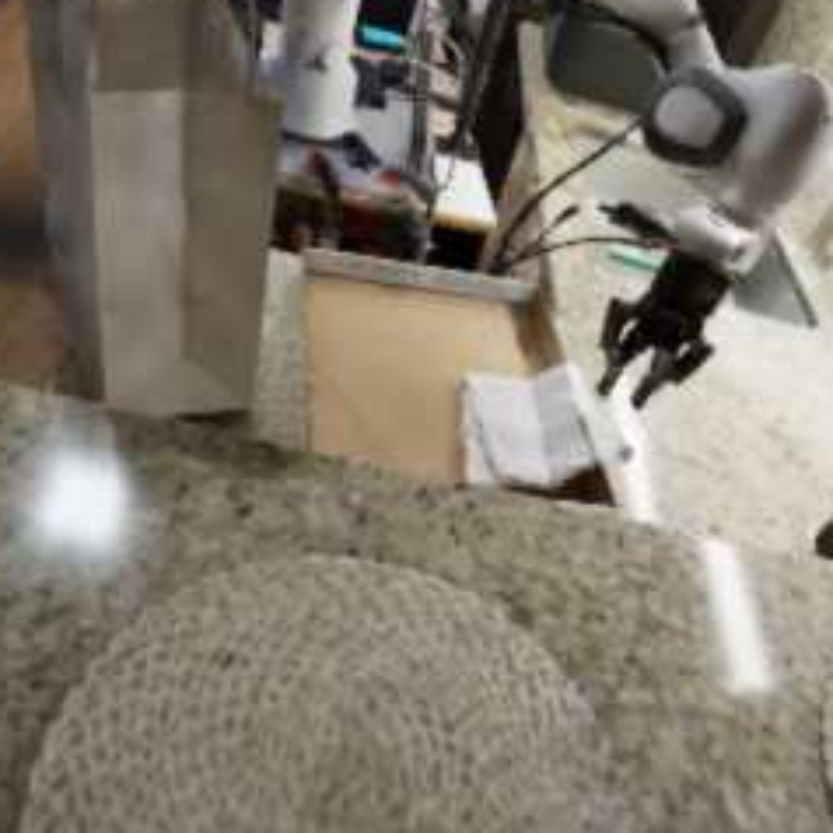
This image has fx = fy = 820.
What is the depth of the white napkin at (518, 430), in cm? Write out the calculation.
Real span: about 16.7 cm
Endpoints: (459, 435), (608, 424)
Span in the image = sqrt((608 - 459)^2 + (435 - 424)^2) = 149 px
Distance = focal length * real span / span in the image = 820 * 16.7 / 149 = 91.9 cm
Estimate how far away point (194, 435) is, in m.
0.68
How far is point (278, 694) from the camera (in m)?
0.54
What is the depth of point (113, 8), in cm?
70.9
